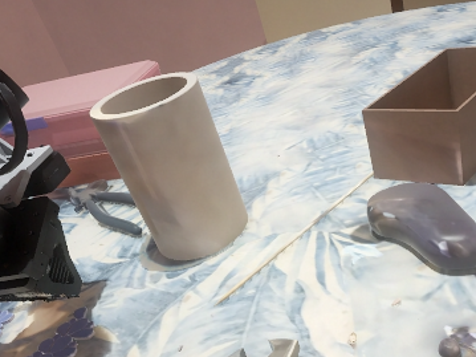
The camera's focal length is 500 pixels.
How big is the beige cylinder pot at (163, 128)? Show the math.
True size: about 18.3 cm
Edges: (136, 82), (219, 249)
Size in the image = sqrt((219 - 136)^2 + (249 - 82)^2) = 186 px
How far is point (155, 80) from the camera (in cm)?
48.7
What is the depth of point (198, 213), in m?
0.47
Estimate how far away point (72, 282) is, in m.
0.44
